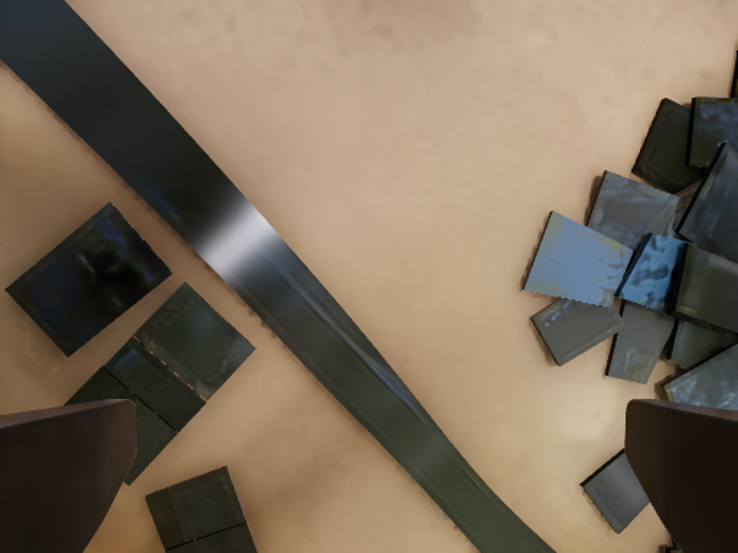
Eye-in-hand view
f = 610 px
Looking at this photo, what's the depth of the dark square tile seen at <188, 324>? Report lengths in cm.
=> The depth is 17.8 centimeters.
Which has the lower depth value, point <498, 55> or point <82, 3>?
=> Going with point <82, 3>.
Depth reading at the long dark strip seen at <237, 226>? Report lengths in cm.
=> Depth: 18.0 centimeters.
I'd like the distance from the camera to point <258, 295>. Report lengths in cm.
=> Approximately 18.2 centimeters.
